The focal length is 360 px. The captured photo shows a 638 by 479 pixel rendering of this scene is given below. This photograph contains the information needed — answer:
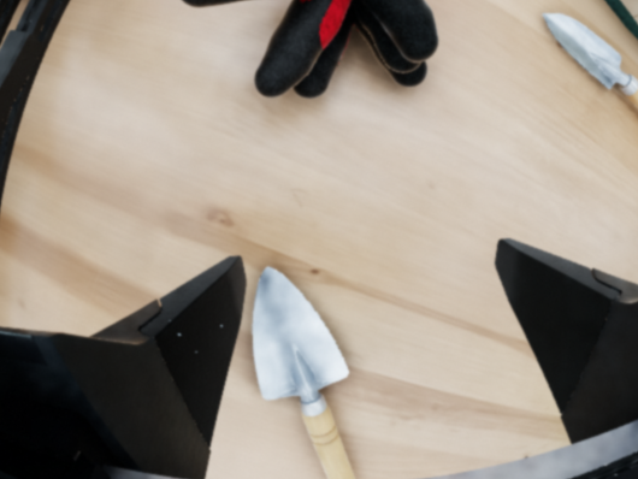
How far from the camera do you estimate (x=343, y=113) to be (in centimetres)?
18.0

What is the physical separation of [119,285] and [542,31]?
30.1 cm

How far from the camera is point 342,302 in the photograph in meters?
0.193

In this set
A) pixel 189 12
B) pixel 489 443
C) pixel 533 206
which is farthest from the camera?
pixel 489 443

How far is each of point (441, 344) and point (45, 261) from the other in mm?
248

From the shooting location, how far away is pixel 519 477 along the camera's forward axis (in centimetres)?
3.8

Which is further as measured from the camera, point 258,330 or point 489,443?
point 489,443

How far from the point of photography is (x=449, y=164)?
0.185 metres

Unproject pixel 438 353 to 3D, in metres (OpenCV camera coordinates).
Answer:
(0.070, 0.067, 0.200)

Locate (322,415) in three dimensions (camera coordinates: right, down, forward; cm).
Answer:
(0.1, 9.7, 18.6)

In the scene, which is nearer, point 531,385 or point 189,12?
point 189,12

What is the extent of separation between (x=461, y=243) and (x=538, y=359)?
4.49 inches

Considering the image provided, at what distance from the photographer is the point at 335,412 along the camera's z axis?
20.3 cm

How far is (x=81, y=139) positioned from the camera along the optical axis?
0.176m

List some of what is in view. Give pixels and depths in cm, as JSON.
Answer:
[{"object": "garden trowel", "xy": [284, 342], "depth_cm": 19.2}]

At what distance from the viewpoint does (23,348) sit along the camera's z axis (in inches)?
1.51

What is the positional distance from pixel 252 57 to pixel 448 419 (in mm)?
247

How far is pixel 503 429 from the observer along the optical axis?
21.1 cm
